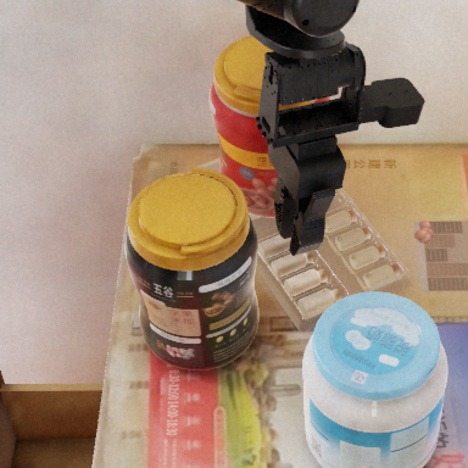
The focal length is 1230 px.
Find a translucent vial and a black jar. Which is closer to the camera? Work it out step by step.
Translucent vial: at (363, 255), depth: about 144.9 cm
Black jar: at (210, 306), depth: about 127.9 cm
Compare the depths: 127.9 < 144.9
Closer to the camera: black jar
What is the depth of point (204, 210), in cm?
126.1
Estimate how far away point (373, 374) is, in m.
1.163
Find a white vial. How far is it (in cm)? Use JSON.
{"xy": [301, 285], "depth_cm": 142.1}
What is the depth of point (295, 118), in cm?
127.0
